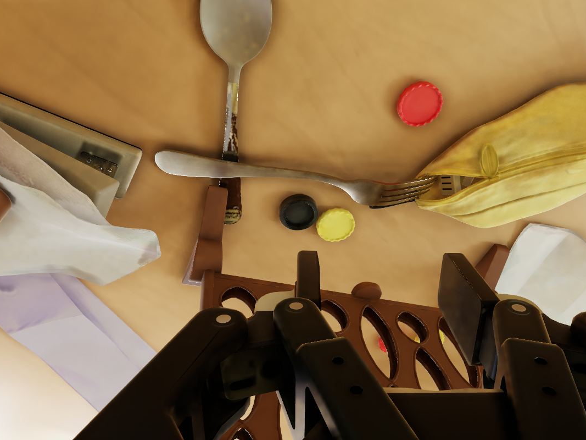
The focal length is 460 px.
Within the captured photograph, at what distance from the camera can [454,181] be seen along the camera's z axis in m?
0.352

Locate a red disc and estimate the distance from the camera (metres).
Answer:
(422, 108), 0.325 metres

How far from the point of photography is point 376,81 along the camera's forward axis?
1.031 ft

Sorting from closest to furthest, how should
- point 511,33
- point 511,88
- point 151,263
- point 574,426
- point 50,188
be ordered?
point 574,426 → point 50,188 → point 511,33 → point 511,88 → point 151,263

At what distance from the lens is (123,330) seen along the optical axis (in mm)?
438

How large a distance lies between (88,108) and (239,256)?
16.4 centimetres

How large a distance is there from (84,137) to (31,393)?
0.320 m

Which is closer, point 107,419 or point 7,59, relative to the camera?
point 107,419

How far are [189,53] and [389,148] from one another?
0.157 metres

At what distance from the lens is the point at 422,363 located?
35.2 centimetres

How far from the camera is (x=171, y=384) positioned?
93 mm

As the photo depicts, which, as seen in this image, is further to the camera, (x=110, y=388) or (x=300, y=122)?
(x=110, y=388)

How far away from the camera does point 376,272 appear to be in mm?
429

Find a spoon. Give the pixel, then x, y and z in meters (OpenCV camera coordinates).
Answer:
[233,37], at (-0.036, -0.111, 0.285)

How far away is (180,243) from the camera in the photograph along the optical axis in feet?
1.258

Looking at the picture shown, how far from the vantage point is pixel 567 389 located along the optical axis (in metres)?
0.084

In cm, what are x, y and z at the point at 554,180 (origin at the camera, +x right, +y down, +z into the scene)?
(19.4, -2.9, 33.6)

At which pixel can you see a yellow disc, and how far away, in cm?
[333,221], 38.0 cm

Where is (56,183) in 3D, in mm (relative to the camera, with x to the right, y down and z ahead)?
(-135, -21, 270)

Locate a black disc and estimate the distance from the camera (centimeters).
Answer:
[300, 216], 37.3 centimeters

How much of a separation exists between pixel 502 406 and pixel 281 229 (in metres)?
0.301

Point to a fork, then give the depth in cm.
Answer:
(385, 192), 33.3 cm
